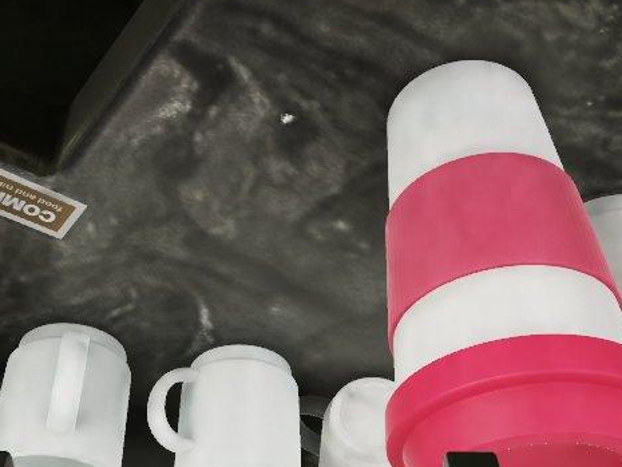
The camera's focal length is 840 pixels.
Operator: Work out how far the small red lid @ column 523, row 403 is from the camera's viewpoint.
A) 25 centimetres B) 18 centimetres
Robot: A
Operator: How much more distant than the spot at column 379, row 14 is the white mug @ column 258, row 394?
A) 16 centimetres B) 133 centimetres C) 32 centimetres D) 65 centimetres
Robot: A
Operator: depth check: the spot at column 64, row 169 beyond the spot at column 230, row 300?
A) No B) Yes
Robot: A
